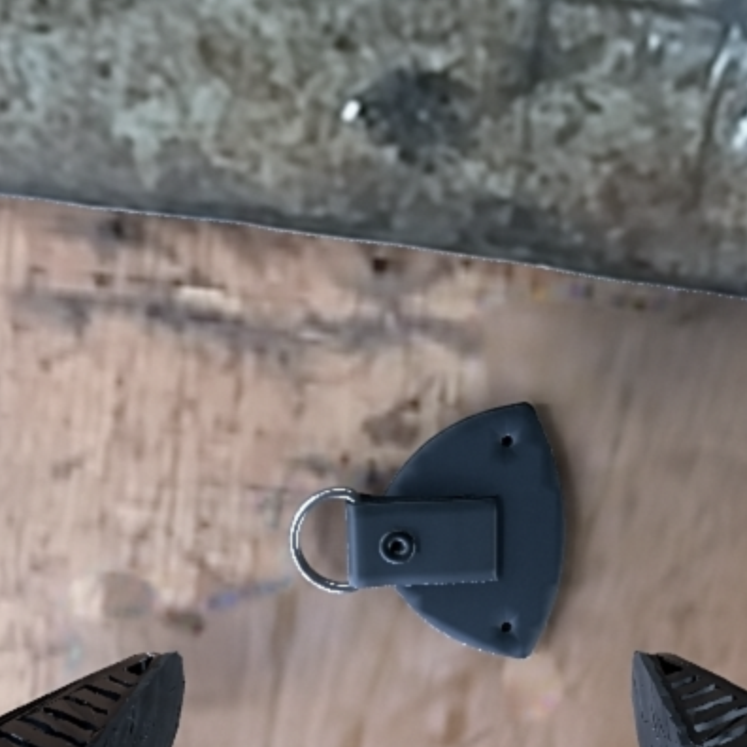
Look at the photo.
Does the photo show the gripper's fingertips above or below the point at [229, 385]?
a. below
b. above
a
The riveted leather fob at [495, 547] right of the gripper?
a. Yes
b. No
a
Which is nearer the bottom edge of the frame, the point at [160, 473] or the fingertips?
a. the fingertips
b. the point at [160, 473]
a
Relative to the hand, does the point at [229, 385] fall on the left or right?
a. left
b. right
a
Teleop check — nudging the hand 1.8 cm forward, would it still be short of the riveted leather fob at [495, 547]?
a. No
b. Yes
b
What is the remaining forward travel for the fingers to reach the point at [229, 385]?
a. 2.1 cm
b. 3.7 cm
b
